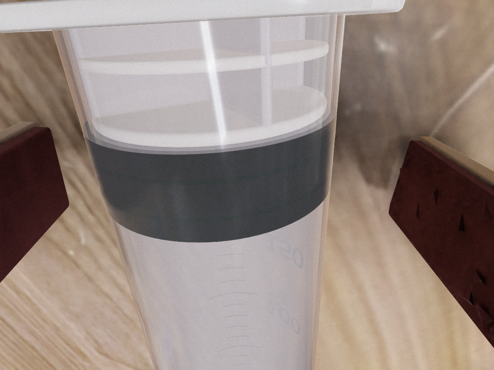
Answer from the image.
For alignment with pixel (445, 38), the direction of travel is right.
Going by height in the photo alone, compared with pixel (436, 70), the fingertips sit lower.
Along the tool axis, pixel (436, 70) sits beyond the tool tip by 1.1 centimeters.
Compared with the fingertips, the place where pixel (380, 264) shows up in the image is lower.
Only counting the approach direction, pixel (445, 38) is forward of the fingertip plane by 1.1 centimeters.
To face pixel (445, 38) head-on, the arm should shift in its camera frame up.
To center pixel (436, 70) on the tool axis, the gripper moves 5.2 centimeters right and 2.3 centimeters up.
